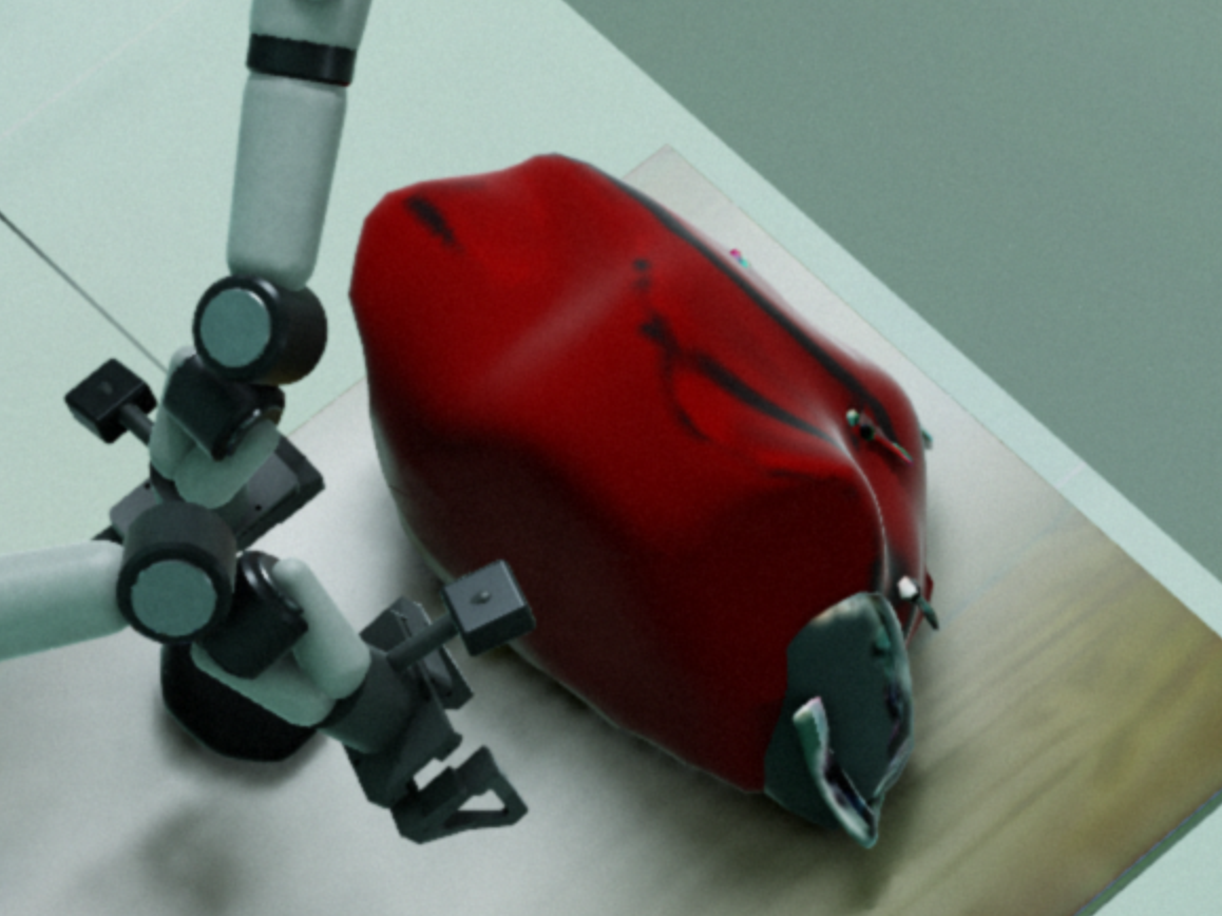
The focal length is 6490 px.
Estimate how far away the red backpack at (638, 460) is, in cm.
408.3
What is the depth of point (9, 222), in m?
5.200
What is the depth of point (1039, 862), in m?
4.099
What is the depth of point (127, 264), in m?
5.183
